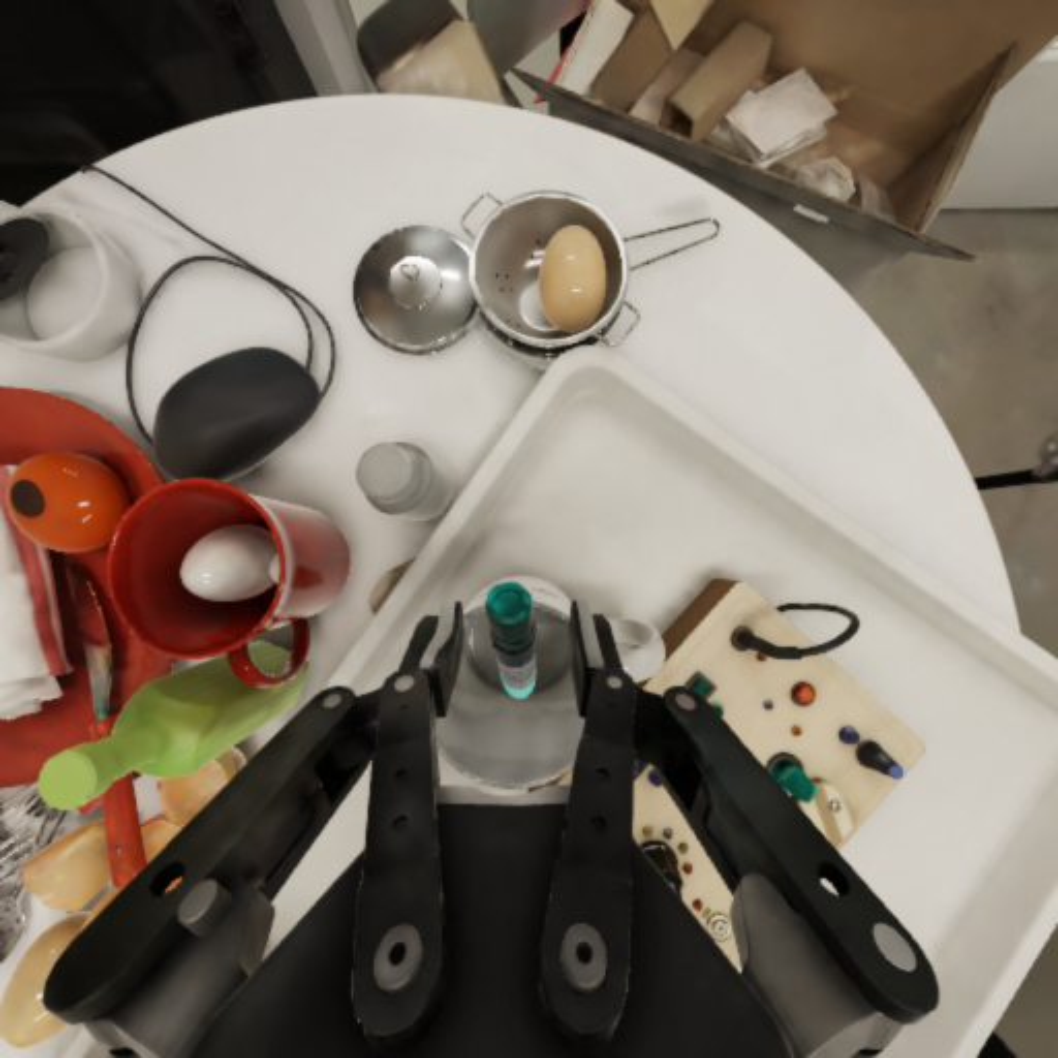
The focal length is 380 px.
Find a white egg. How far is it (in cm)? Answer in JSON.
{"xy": [224, 552], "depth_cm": 21.0}
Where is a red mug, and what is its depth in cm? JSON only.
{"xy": [319, 550], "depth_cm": 22.4}
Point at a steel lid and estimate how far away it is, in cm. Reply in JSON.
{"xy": [399, 308], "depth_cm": 25.9}
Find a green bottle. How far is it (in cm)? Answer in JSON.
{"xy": [160, 726], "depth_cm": 17.4}
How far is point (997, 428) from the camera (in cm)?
99.9
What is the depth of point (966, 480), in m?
0.27
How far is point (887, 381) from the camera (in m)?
0.27
